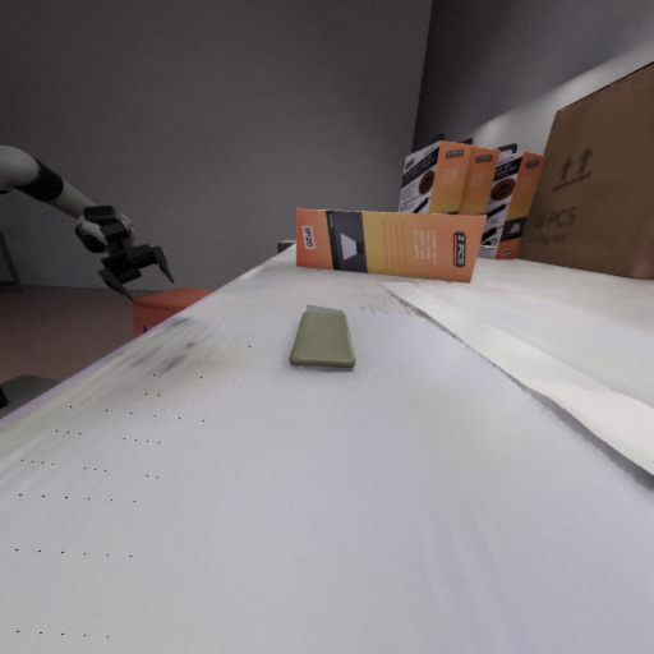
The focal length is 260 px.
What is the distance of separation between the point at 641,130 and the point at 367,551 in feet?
1.735

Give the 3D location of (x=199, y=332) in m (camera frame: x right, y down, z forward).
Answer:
(-0.049, 0.002, 0.100)

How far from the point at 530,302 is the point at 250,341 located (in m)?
0.184

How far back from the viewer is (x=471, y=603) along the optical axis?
3.1 centimetres

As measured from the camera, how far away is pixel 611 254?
0.336 meters

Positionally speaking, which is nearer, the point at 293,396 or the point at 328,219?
the point at 293,396

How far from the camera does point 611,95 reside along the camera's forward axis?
13.62 inches

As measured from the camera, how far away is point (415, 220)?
222 mm

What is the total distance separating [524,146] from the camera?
106.4cm

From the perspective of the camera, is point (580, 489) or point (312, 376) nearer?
point (580, 489)

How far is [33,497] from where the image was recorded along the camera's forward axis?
39 millimetres

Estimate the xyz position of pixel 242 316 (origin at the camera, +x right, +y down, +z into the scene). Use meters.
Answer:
(-0.039, -0.005, 0.121)

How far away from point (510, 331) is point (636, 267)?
347mm

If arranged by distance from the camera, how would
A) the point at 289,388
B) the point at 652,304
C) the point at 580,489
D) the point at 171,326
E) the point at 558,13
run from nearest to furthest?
the point at 580,489 → the point at 289,388 → the point at 171,326 → the point at 652,304 → the point at 558,13

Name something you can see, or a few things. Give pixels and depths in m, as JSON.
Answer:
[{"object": "olive green tapered block", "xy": [331, 328], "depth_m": 0.099}]

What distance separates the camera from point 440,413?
0.205ft

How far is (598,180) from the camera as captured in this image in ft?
1.171

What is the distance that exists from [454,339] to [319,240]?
0.181m
